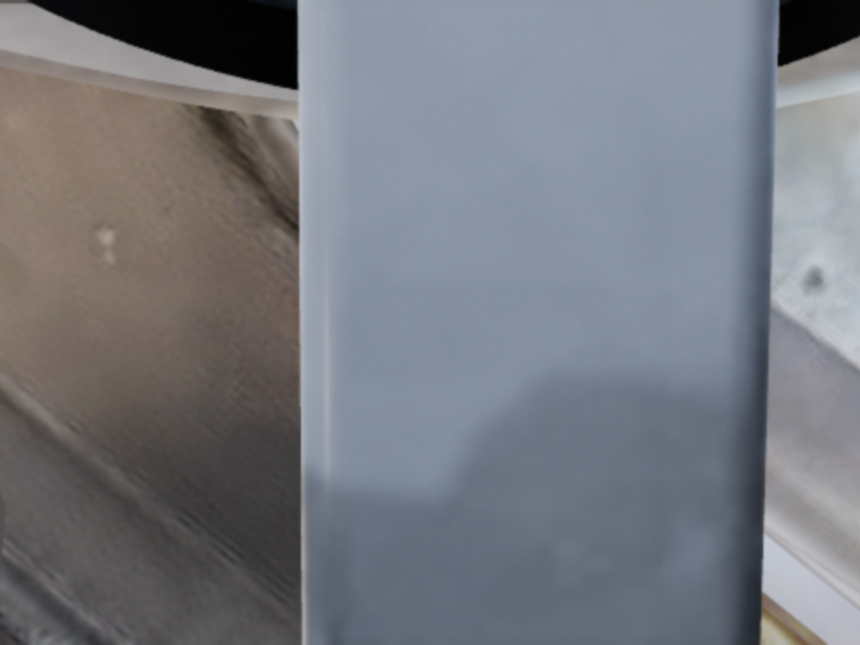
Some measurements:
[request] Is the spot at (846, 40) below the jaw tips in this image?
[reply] no
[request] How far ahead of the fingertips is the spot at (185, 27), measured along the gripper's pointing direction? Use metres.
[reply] 0.019 metres
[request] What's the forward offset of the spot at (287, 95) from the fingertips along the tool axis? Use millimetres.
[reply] 38 millimetres
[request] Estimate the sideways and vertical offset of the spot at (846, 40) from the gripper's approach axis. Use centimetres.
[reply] 3.0 centimetres to the right, then 2.6 centimetres up
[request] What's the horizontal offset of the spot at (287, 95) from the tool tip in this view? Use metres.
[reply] 0.019 metres to the left
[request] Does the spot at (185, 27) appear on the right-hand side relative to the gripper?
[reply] no
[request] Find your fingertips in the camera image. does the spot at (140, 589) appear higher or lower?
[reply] lower
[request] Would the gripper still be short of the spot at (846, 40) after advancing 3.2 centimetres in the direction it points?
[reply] no
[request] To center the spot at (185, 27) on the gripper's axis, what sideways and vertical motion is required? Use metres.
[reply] 0.023 metres to the left, then 0.026 metres up
